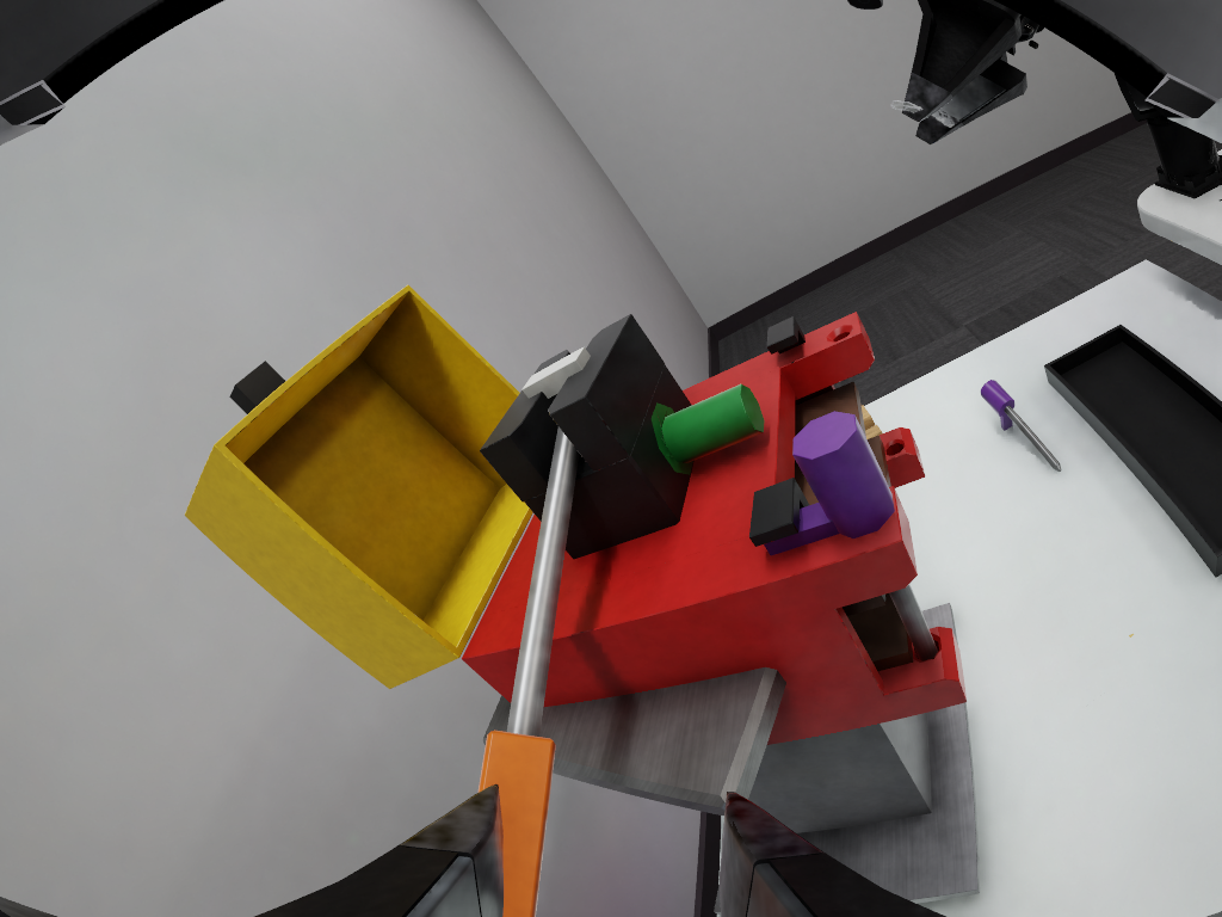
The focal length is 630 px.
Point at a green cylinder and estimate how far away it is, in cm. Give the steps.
Pixel: (695, 422)
Endpoints: (664, 443), (758, 405)
Size in pixels = sqrt((758 - 664)**2 + (443 - 405)**2) = 101 px
True size ~ 3.3 cm
Depth = focal length * true size / size in pixels = 630 * 3.3 / 101 = 20.6 cm
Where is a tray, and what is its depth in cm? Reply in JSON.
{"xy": [1131, 407], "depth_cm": 35.0}
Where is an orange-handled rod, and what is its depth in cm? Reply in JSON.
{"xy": [522, 771], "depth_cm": 12.8}
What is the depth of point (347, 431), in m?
0.28
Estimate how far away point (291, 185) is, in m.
0.78
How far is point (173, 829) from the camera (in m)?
0.34
